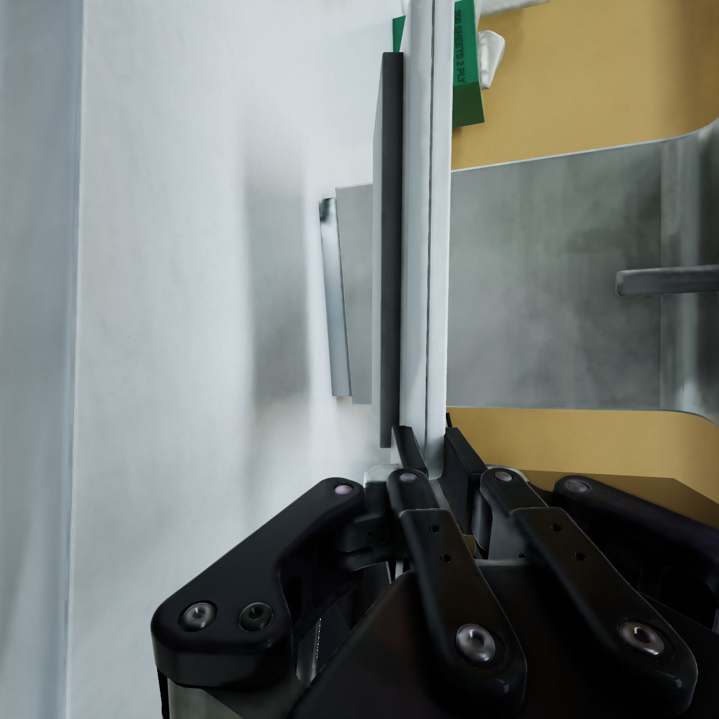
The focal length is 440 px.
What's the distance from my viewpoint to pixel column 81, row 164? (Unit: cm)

15.2 cm

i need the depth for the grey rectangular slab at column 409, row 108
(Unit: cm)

15.2 cm

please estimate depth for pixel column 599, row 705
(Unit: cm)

6.2 cm

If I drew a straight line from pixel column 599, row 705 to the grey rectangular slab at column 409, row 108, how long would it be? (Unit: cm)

16.4 cm

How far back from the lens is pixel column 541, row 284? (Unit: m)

0.306 m

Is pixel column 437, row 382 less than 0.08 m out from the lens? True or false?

false

